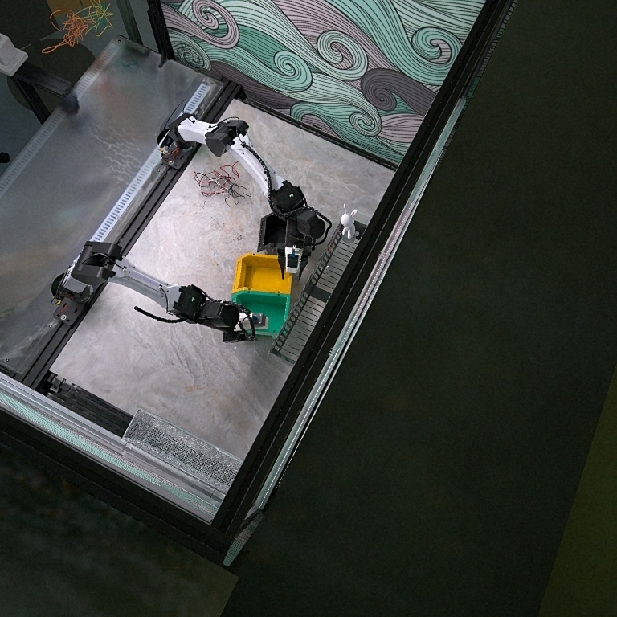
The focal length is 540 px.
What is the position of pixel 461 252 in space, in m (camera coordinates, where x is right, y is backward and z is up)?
(0.735, -2.596, 0.268)

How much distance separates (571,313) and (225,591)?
2.004 metres

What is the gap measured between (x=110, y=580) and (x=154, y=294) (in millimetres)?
645

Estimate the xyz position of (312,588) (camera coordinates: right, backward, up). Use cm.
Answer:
(1.4, -211.0, -109.3)

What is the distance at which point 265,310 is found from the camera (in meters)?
1.663

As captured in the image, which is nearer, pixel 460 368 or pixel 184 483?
pixel 184 483

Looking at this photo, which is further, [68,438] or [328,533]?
[328,533]

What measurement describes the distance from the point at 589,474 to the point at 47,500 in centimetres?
203.4

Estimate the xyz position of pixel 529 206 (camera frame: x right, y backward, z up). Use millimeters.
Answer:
(1098, -2692, 510)

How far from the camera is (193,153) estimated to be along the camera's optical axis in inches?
72.09

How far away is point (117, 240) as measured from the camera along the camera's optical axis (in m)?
1.719

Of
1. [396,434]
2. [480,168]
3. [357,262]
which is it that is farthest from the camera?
[480,168]

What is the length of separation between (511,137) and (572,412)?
4.665 feet

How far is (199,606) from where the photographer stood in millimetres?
1028

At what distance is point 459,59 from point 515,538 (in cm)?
200.9

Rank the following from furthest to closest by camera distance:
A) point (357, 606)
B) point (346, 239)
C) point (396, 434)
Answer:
point (396, 434)
point (357, 606)
point (346, 239)

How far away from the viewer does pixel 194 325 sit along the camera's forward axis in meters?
1.642

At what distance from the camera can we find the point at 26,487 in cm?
124.4

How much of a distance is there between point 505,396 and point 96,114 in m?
1.985

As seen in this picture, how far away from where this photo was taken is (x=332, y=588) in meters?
2.113

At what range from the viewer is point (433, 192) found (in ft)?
8.845

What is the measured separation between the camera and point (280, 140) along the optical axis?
1865mm

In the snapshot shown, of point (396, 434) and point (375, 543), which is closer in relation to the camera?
point (375, 543)
